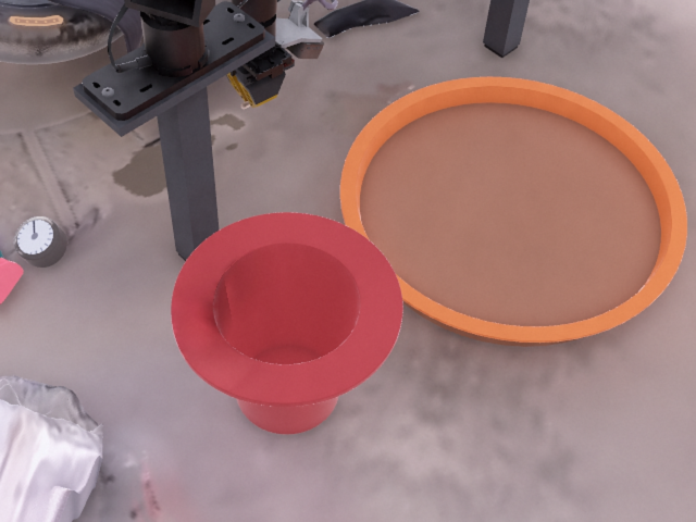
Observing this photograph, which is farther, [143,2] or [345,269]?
[345,269]

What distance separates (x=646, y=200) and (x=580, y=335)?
0.913 ft

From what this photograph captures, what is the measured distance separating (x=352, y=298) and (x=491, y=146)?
43.8 cm

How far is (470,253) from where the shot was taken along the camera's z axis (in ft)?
4.47

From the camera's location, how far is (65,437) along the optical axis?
1.10 meters

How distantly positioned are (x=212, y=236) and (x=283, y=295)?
119 millimetres

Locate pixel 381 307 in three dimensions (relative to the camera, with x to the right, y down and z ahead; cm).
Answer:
(3.6, 5.0, 111.2)

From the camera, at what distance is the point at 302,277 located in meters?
1.20

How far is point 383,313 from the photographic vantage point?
1.11 metres

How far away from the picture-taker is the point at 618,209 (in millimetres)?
1420

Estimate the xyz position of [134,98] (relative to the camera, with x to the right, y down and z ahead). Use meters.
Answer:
(-0.218, -0.166, 1.058)

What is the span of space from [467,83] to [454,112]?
47 millimetres

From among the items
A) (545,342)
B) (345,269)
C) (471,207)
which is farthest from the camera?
(471,207)

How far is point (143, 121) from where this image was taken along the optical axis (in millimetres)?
1064

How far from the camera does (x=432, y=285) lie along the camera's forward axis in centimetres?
132.8

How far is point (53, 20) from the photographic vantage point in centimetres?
140.2

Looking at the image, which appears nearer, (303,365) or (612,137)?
(303,365)

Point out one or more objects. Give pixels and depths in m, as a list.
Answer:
- pink tyre inflator [36,235]: 1.339 m
- orange round basin [460,224]: 1.392 m
- red bucket [271,347]: 1.287 m
